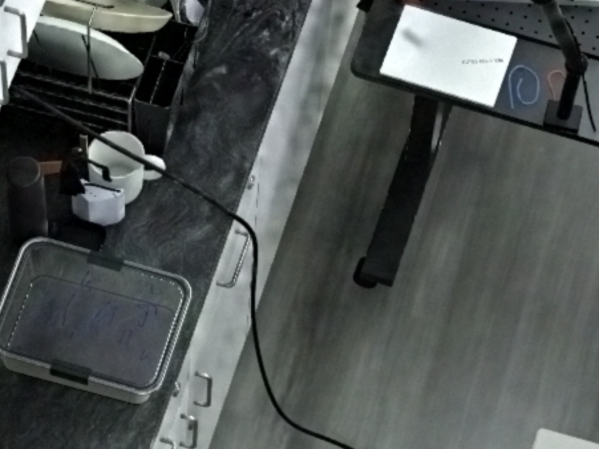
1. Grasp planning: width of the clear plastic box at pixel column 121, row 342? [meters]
0.3 m.
